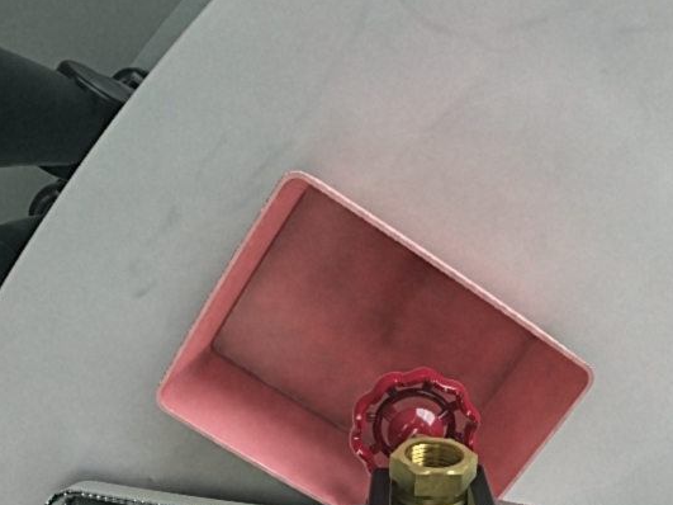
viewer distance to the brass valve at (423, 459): 19.0 centimeters.
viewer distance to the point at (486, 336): 29.3 centimeters.
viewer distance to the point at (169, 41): 100.6 centimeters.
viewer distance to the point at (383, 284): 29.1 centimeters.
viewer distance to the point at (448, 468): 17.1 centimeters.
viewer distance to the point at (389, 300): 29.2 centimeters.
